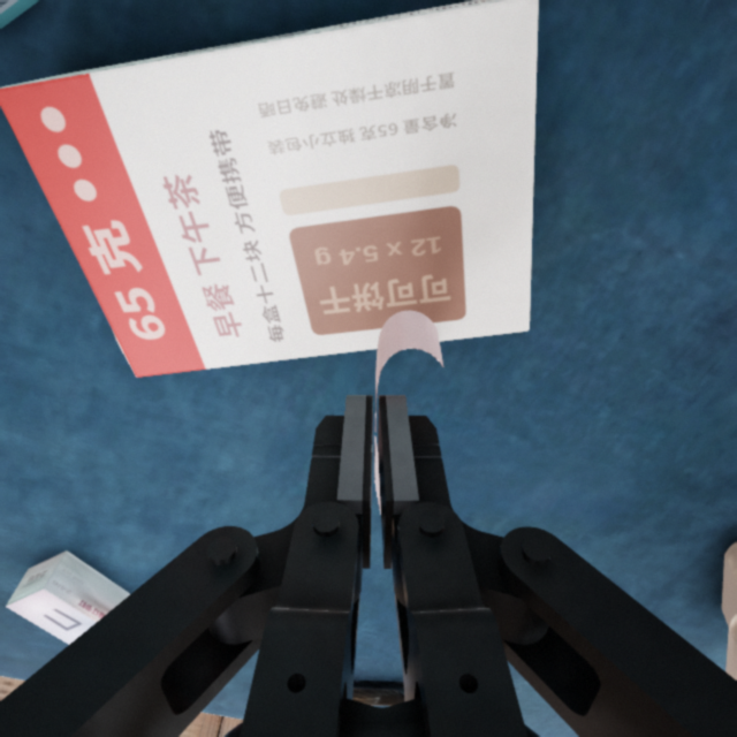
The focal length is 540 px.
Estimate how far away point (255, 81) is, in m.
0.145
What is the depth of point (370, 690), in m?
0.423
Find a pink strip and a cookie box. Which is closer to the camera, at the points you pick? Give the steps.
Pink strip: at (400, 332), depth ≈ 13.1 cm
Cookie box: at (242, 212), depth ≈ 16.5 cm
Compare the depths: 13.1 < 16.5
Closer: pink strip
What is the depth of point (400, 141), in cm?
15.3
